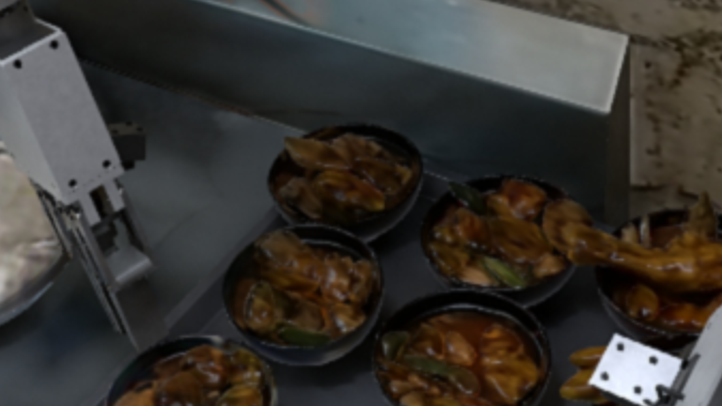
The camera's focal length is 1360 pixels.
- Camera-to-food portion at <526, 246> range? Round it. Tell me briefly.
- I'd say 36 inches.
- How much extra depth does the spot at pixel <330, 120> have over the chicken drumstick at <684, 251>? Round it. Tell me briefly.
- Roughly 8 inches farther from the camera.
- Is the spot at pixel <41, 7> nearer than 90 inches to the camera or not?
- yes
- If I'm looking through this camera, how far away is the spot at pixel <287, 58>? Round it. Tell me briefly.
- I'd estimate 41 inches.
